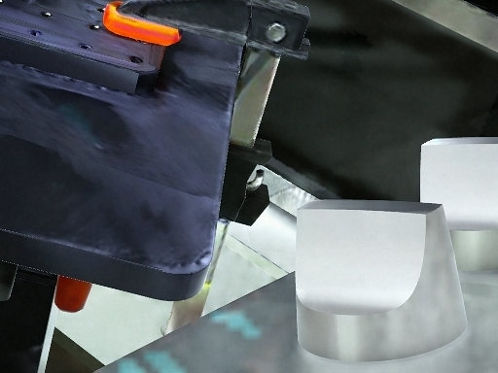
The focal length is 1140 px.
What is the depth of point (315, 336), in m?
0.32
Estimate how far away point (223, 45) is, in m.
0.65
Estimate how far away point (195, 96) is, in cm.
58.4
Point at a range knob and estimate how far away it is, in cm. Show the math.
Pixel: (348, 294)
Edge pixels: (295, 281), (460, 281)
Span in the image = 460 - 295 = 165 px
Real span ≈ 4.7 cm
Distance = focal length * real span / span in the image = 1140 * 4.7 / 165 = 32.5 cm
